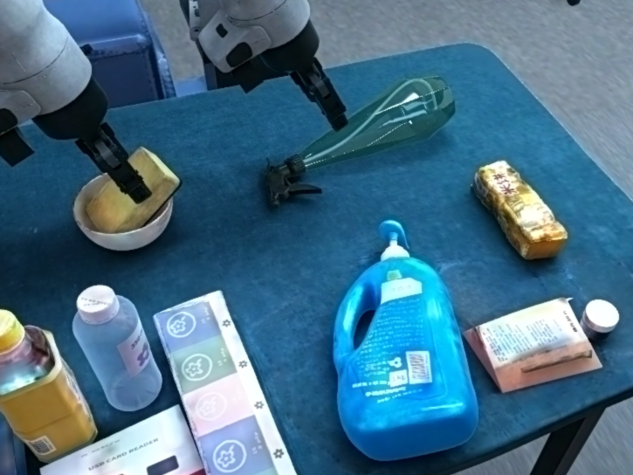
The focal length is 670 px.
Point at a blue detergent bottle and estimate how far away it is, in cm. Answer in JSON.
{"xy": [416, 395], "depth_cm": 65.3}
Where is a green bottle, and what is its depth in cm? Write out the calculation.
Location: (407, 111)
Edges: (339, 162), (447, 85)
Size in pixels = sqrt((447 - 339)^2 + (162 - 85)^2) = 133 px
Real size ≈ 19.8 cm
Depth = focal length * real size / size in pixels = 670 * 19.8 / 133 = 99.7 cm
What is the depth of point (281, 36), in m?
0.754
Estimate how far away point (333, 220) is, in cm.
91.7
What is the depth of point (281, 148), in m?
1.013
